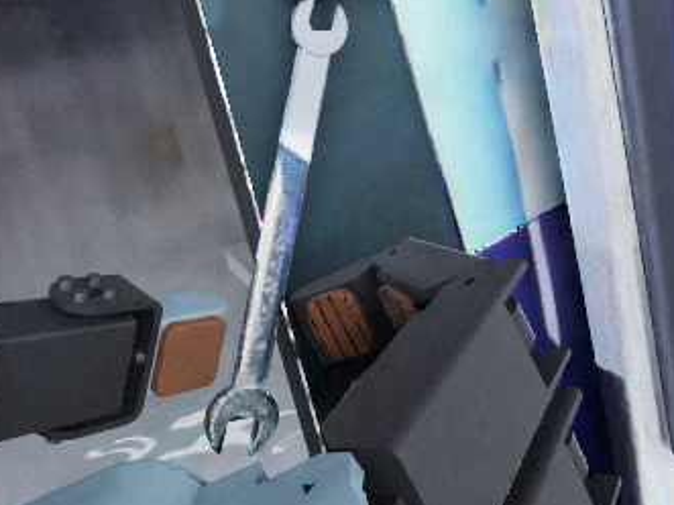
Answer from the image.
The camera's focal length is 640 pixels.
Measured in 3D, the distance from the silver wrench at [312, 80] to the spot at [434, 13] is 4.5 centimetres.
Weighing the silver wrench at [312, 80] against the spot at [66, 406] for camera distance, the nearer is the spot at [66, 406].
From the camera's viewpoint, the farther of the spot at [269, 198] and the spot at [15, 196] is the spot at [15, 196].
From where the picture was taken, the spot at [434, 13] is about 18.2 centimetres away.
The camera's distance to the spot at [652, 398] comes out to 18.6 centimetres.
Measured from the camera, the spot at [361, 451] is 8.5 centimetres away.
The camera sees the spot at [212, 300] at a depth of 17.1 centimetres.
A string stretched from the spot at [212, 300] to the spot at [269, 198] would measure 3.1 centimetres.
